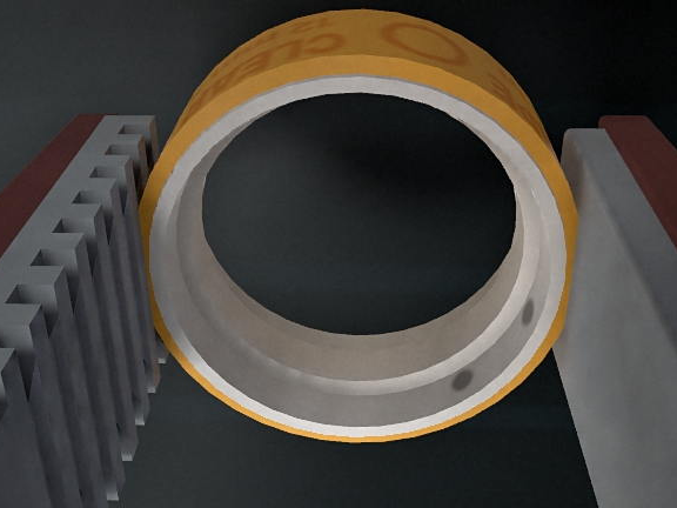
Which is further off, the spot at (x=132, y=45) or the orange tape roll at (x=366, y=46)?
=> the spot at (x=132, y=45)
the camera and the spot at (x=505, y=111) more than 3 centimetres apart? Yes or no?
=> yes
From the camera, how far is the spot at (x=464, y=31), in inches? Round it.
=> 4 inches
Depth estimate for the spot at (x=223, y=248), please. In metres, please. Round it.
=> 0.11 metres
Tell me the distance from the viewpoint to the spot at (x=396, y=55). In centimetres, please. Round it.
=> 6 centimetres
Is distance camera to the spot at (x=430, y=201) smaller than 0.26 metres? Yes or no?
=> yes
